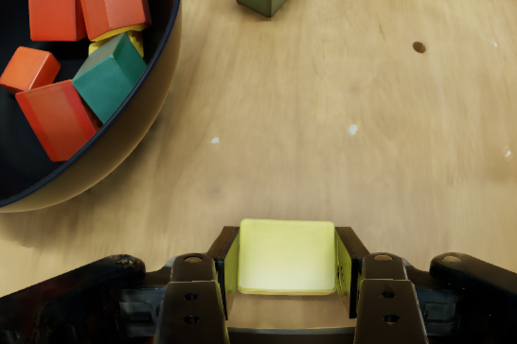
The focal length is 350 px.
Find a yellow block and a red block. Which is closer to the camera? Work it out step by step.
Yellow block: pixel (270, 265), depth ≈ 12.3 cm
Red block: pixel (99, 1), depth ≈ 15.0 cm
Comparison: 12.3 < 15.0
Closer: yellow block
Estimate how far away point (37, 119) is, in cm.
14.3
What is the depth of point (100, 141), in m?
0.106
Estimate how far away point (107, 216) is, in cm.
15.9
